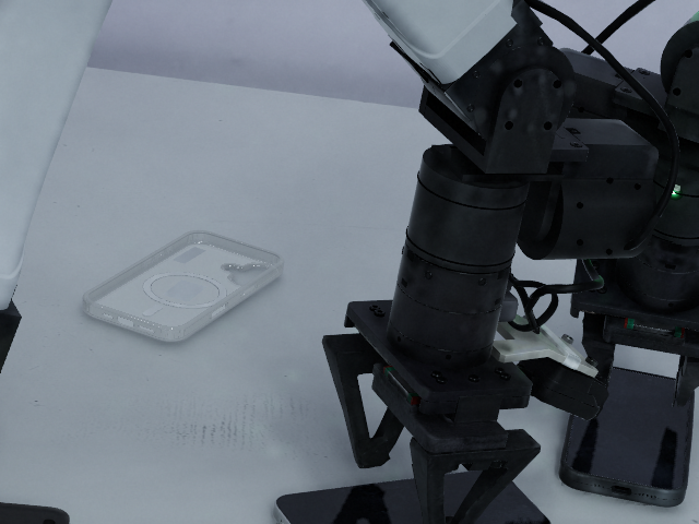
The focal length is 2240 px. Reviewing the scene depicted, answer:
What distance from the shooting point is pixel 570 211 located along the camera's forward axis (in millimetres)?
1156

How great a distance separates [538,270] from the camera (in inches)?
62.79

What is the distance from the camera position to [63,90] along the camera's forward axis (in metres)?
1.01

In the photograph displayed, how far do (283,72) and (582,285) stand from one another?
730mm

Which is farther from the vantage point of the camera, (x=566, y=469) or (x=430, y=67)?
(x=566, y=469)

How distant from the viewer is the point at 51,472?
4.085ft

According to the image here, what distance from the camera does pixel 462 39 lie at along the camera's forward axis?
3.528 ft

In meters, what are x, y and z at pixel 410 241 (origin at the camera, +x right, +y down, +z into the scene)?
(0.031, -0.010, 1.159)

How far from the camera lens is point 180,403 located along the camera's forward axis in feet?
4.39

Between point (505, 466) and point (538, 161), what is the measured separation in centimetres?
16.5

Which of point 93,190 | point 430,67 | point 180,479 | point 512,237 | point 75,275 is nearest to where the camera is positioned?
point 430,67

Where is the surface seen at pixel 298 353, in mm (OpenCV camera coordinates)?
(-32, 58, 1421)

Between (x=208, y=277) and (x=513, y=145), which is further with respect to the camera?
(x=208, y=277)

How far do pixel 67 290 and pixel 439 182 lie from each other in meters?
0.40

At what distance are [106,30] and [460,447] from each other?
0.80 metres

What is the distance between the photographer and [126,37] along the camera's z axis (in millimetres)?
1846

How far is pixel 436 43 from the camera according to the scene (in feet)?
3.52
